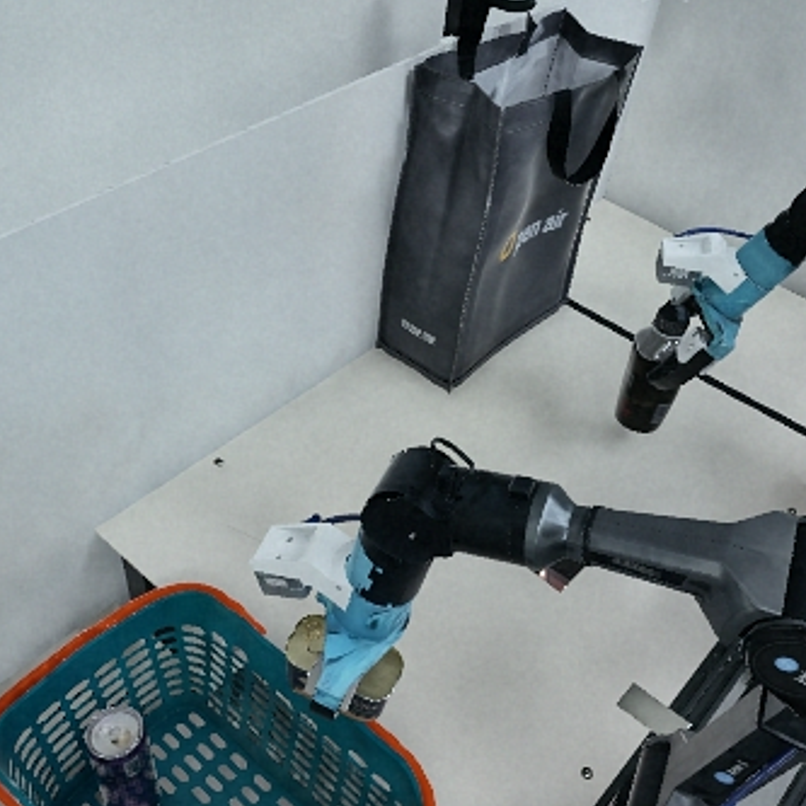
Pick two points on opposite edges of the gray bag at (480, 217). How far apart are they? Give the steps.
Real size ≈ 47.3 cm
Opposite edges: (432, 382), (540, 19)
Size in pixels = √((540 - 432)² + (382 - 19)²) = 379 px
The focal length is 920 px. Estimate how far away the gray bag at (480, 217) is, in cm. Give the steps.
Distance = focal length × real size / size in pixels = 920 × 47.3 / 379 = 114.8 cm
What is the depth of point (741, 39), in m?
1.36
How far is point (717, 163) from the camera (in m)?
1.48
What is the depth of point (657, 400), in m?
1.13
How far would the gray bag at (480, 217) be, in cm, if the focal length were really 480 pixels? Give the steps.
Distance = focal length × real size / size in pixels = 480 × 47.3 / 379 = 59.9 cm
